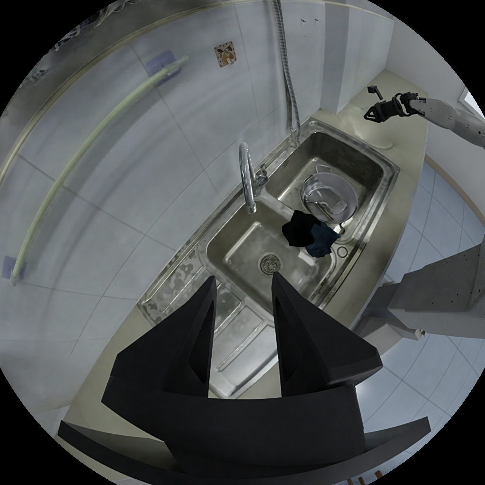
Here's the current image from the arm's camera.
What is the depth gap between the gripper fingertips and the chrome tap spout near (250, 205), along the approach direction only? Still 30.3 cm.
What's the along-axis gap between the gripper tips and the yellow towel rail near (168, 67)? 25.3 cm ahead.
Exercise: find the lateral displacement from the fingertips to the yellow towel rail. It's 12.8 cm left.
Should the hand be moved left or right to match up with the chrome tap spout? Right!
